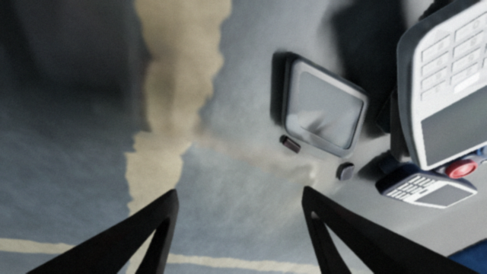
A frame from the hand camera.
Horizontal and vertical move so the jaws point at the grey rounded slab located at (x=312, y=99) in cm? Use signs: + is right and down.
[+6.1, -4.4]
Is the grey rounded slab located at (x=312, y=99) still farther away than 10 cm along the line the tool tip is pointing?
no
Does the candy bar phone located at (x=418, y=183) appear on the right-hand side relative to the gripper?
yes
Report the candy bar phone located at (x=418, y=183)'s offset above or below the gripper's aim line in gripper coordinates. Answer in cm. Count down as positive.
+5.6
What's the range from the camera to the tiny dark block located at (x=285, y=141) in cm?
19.3
